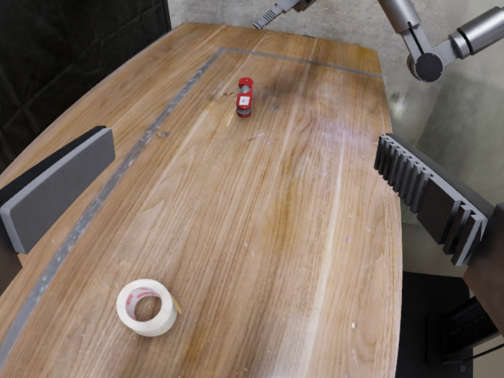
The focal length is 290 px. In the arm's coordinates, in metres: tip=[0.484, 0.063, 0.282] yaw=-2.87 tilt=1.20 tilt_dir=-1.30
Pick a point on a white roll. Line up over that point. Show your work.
White roll: at (127, 295)
Spot straight below the gripper: (241, 335)
Gap right in the image ≈ -0.133 m
Gap up in the image ≈ 0.029 m
Image right, in the arm's axes = (cos(yaw), sin(yaw)) = (cos(-2.87), sin(-2.87)) = (-0.963, -0.268)
Image up, in the arm's axes = (-sin(yaw), cos(yaw)) = (0.268, -0.963)
Move = gap right × image right + gap up × image up = -0.133 × (-0.963, -0.268) + 0.029 × (0.268, -0.963) = (0.136, 0.008) m
Target = tip + move = (0.484, 0.063) + (0.136, 0.008) = (0.620, 0.071) m
Distance to move = √(0.136² + 0.008²) = 0.136 m
Already lined up (within 0.02 m)? 0.136 ≥ 0.02, so no
